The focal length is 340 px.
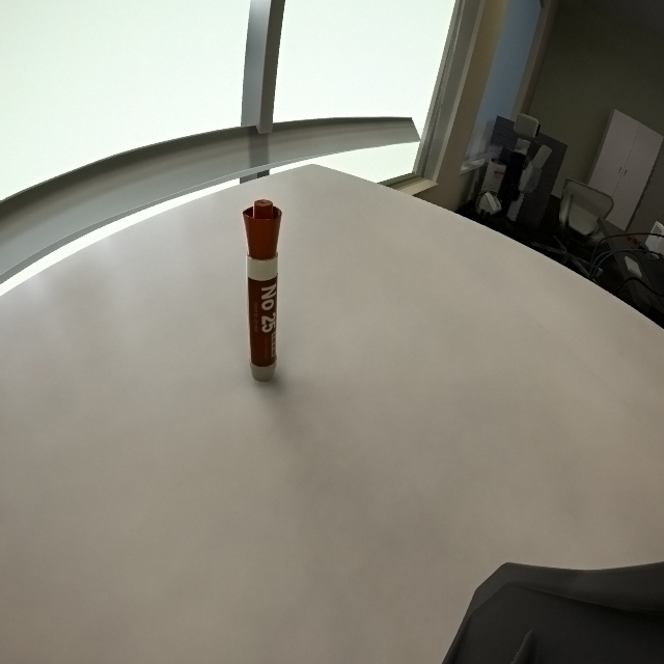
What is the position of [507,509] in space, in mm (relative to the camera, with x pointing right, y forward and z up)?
(113, 181, -115)

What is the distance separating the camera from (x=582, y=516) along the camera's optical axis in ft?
0.573

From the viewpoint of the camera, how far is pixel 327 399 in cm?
23.2

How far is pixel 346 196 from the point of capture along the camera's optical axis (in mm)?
520

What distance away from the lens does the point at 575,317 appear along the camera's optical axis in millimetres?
359

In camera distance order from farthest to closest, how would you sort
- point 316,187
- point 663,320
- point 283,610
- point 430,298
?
point 663,320 > point 316,187 > point 430,298 > point 283,610

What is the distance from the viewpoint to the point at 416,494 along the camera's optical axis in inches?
7.36

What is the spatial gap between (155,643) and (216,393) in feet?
0.537

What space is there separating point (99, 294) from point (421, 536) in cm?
33.7

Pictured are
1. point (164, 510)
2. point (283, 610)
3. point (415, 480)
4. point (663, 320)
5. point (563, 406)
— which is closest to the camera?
point (283, 610)

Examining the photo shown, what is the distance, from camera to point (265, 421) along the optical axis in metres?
0.213

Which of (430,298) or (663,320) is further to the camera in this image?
(663,320)

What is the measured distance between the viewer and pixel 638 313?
0.411 m

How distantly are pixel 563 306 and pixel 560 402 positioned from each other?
0.596 feet

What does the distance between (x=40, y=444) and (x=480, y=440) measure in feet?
1.007

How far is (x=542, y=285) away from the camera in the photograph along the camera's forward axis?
15.89 inches

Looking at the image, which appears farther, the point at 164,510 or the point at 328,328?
the point at 328,328

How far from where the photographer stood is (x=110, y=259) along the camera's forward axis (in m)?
0.323

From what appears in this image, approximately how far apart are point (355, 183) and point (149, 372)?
0.495 m

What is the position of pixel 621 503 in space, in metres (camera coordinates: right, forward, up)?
(0.230, 0.179, -0.136)

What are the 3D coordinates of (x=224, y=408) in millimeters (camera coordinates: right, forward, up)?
(-71, 215, -50)

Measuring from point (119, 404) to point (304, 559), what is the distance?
6.18 inches

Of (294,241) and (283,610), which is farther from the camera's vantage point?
(294,241)
